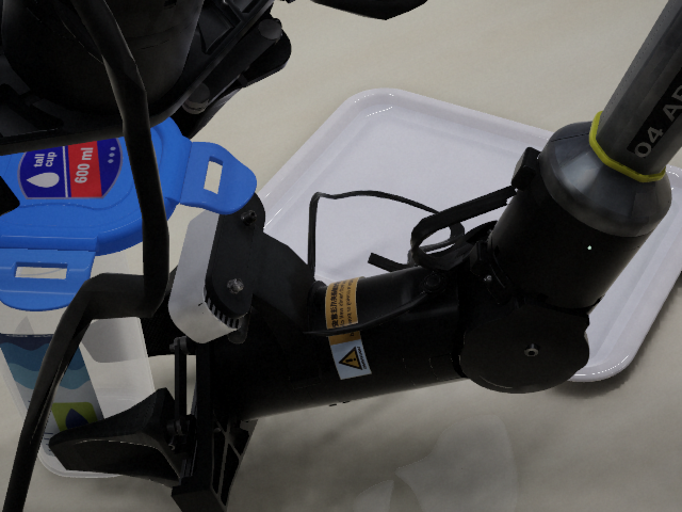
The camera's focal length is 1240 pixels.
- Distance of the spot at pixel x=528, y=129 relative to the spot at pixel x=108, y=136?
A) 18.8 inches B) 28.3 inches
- A) 18.8 inches
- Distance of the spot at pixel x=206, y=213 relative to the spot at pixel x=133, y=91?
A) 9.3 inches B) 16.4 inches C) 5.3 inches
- B) 16.4 inches
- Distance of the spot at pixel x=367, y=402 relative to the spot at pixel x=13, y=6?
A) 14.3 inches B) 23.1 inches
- A) 14.3 inches
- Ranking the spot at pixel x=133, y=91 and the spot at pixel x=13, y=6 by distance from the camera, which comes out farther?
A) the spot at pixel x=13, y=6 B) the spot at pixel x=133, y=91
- A) the spot at pixel x=13, y=6
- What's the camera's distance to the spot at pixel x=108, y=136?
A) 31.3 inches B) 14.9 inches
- B) 14.9 inches
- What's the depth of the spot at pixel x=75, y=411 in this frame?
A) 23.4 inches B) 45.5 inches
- A) 23.4 inches
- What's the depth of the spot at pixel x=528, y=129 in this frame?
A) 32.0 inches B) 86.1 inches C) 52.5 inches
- A) 32.0 inches
